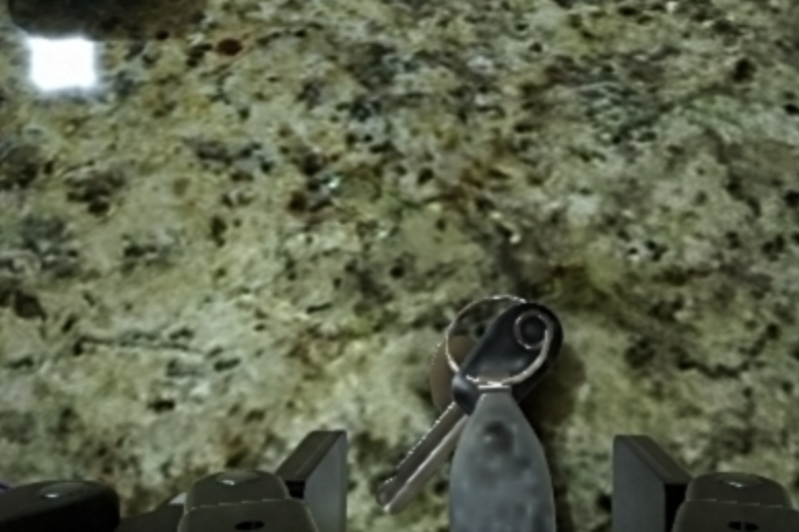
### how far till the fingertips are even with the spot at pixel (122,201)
68mm

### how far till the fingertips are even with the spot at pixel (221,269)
60mm

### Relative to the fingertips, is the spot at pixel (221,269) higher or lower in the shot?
higher

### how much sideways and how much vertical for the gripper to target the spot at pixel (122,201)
100mm left, then 60mm up

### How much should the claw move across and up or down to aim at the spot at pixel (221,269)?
69mm left, then 41mm up

